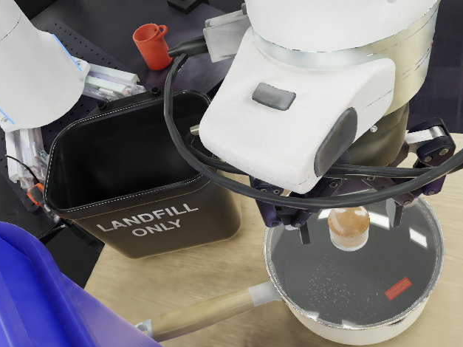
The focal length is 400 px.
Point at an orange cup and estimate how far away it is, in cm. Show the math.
Pixel: (156, 57)
Endpoints: (138, 49), (166, 44)
Apparent size = sqrt((166 - 138)^2 + (49 - 44)^2) = 28 px
Physical size ≈ 5.3 cm
Distance = focal length * physical size / apparent size = 400 * 5.3 / 28 = 75.7 cm
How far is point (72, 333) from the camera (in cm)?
16.8
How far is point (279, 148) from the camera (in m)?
0.176
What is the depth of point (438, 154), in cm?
27.3
